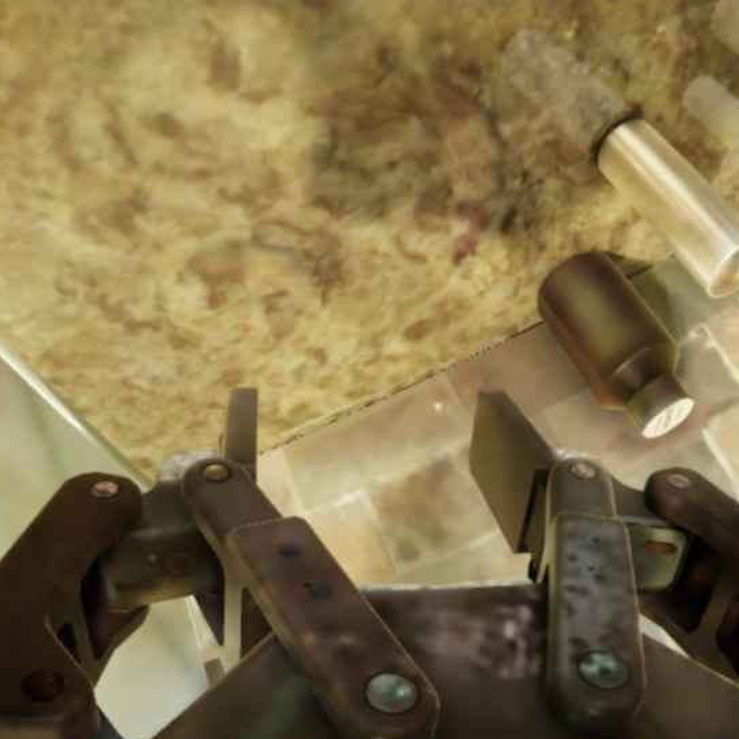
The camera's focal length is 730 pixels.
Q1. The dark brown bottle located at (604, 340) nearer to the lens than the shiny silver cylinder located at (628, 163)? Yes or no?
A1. no

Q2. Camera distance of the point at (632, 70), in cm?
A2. 26.6 cm

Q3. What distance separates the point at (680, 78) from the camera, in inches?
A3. 11.0 in

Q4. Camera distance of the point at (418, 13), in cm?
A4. 21.3 cm

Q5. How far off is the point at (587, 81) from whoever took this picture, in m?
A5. 0.262 m

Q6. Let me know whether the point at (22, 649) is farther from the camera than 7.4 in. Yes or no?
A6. no

